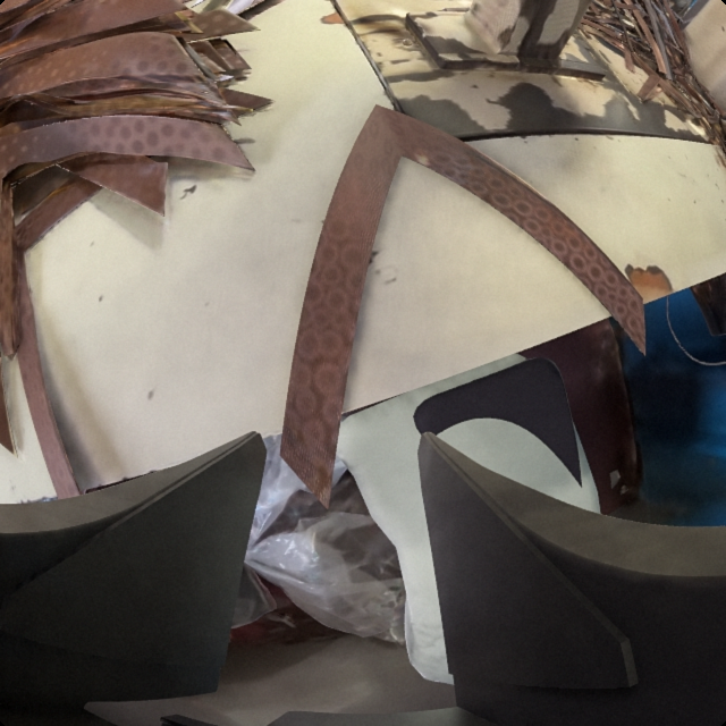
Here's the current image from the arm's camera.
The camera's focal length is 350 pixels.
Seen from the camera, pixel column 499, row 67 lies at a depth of 160 millimeters.
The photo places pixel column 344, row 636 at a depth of 856 millimeters.
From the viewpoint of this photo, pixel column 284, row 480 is 639 millimeters away.
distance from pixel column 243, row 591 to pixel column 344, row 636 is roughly 414 millimeters
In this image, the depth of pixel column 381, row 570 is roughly 648 millimeters.
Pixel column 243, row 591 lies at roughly 684 millimeters from the camera.
